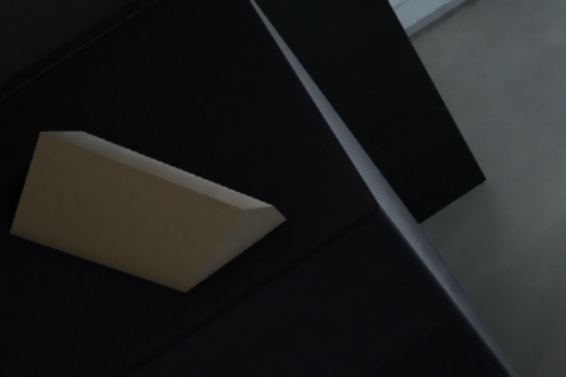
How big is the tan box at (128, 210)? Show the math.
True size ≈ 20.9 cm
Edges: (26, 176), (246, 249)
Size in the image = √((246 − 26)² + (249 − 176)²) = 232 px
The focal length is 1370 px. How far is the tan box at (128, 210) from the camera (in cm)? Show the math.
Distance from the camera = focal length × true size ÷ size in the image = 1370 × 20.9 ÷ 232 = 123.4 cm
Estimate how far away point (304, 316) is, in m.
1.324
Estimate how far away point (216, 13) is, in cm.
137.0
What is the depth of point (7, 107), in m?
1.378
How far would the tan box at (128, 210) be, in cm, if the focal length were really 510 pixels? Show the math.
Distance from the camera = focal length × true size ÷ size in the image = 510 × 20.9 ÷ 232 = 45.9 cm
